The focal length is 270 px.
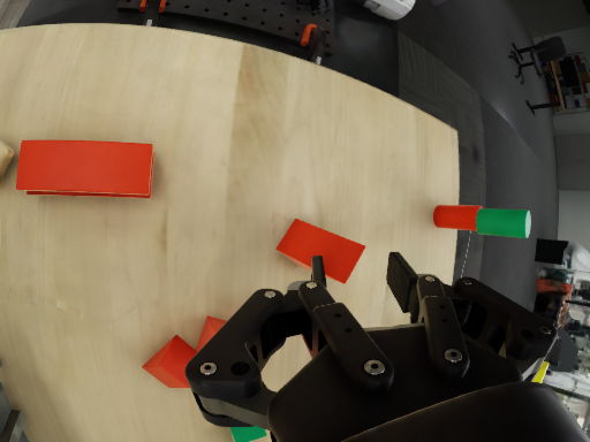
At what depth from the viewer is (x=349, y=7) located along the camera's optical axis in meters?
0.363

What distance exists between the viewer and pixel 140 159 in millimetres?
134

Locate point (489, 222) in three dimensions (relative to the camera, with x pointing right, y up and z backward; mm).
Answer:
(207, -2, -238)

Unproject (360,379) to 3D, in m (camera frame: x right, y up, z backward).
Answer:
(0.017, -0.042, -0.062)

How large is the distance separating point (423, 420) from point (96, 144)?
0.176m

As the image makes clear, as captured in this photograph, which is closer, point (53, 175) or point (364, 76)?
point (53, 175)

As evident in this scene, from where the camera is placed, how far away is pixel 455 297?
0.109 meters

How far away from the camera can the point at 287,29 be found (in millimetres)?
300

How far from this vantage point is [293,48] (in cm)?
31.9

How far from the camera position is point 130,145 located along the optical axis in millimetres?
131

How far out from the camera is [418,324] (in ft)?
0.301

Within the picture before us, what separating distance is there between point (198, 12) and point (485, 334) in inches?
15.46

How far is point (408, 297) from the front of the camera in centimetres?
12.8

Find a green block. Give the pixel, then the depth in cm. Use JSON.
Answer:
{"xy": [485, 221], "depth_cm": 24.2}

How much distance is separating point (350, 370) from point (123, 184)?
0.142 m

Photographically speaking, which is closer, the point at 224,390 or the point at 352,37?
the point at 224,390

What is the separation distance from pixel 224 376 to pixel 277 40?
372 millimetres

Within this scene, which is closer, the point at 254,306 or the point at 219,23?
the point at 254,306

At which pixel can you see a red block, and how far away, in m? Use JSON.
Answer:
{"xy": [333, 251], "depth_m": 0.186}
